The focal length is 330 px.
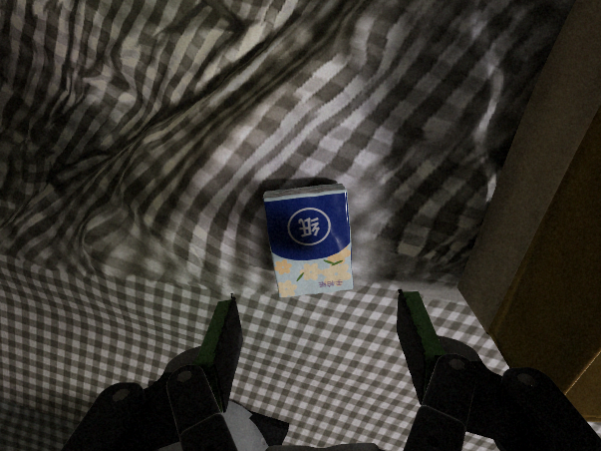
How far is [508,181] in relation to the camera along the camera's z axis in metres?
0.19

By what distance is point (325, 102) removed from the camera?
21.7cm

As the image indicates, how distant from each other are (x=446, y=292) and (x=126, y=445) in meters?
0.25

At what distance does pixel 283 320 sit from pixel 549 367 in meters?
0.21

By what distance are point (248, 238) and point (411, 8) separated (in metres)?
0.18

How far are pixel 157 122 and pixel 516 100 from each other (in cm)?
28.4

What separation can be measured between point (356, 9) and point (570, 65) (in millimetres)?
124

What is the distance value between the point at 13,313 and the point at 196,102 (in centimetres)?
33.2

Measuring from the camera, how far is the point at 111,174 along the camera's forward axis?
0.30 metres

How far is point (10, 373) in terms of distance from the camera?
1.391 feet

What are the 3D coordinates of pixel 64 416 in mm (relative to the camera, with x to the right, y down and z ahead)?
(-311, 251, 445)

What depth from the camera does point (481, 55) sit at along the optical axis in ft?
0.63

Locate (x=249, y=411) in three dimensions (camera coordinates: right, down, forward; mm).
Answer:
(-61, 225, 403)

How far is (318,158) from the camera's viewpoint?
219mm

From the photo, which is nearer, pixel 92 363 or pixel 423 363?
pixel 423 363

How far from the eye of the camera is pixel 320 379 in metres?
0.37

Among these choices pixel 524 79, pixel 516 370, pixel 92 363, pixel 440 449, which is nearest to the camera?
pixel 440 449

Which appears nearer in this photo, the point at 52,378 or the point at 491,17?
the point at 491,17

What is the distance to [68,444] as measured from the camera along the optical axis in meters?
0.09

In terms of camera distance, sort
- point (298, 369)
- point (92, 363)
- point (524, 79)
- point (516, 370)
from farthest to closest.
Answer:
point (92, 363)
point (298, 369)
point (524, 79)
point (516, 370)

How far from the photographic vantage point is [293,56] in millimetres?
243

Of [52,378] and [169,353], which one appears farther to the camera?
[52,378]

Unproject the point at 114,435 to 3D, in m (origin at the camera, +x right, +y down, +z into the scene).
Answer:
(-0.052, 0.059, 0.094)
